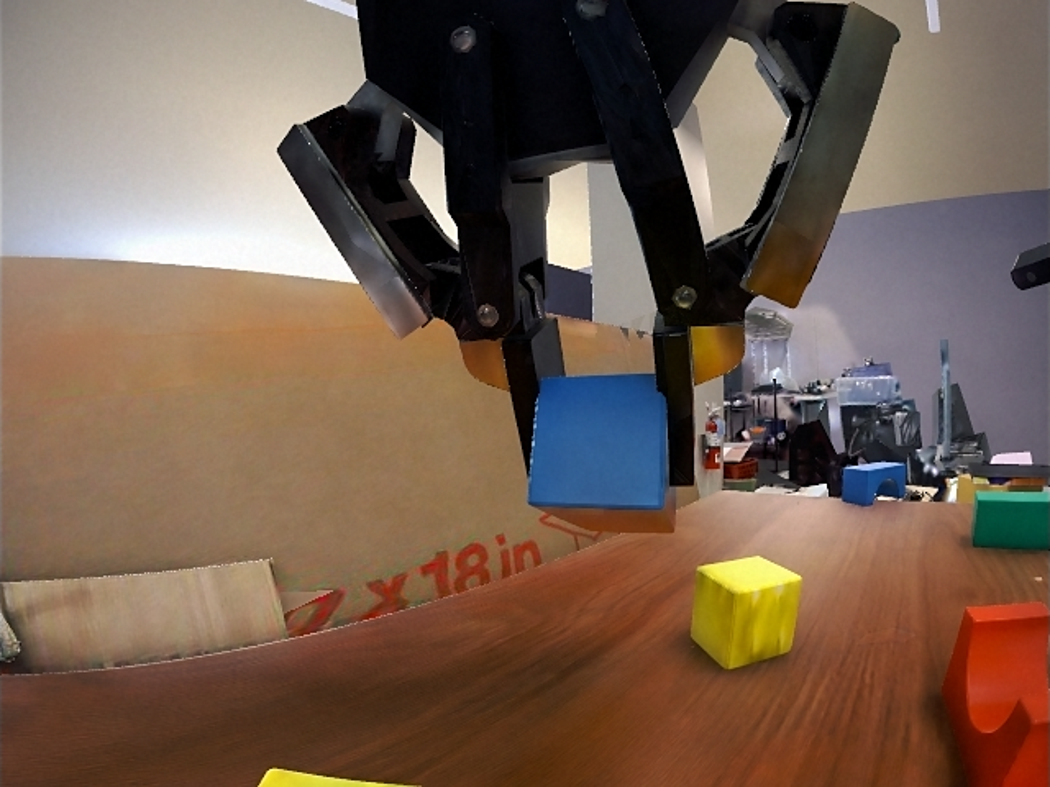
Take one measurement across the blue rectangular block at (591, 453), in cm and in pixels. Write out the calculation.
Real size ≈ 2.8 cm
Endpoints: (531, 453), (667, 453)
Size in the image = 667 - 531 = 136 px
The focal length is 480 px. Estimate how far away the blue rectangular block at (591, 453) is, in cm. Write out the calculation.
Distance = focal length × real size / size in the image = 480 × 2.8 / 136 = 9.9 cm
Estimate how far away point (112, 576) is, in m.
0.124
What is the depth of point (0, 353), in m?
0.108
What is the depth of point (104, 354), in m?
0.145
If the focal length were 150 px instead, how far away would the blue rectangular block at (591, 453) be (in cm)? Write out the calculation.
Distance = focal length × real size / size in the image = 150 × 2.8 / 136 = 3.1 cm
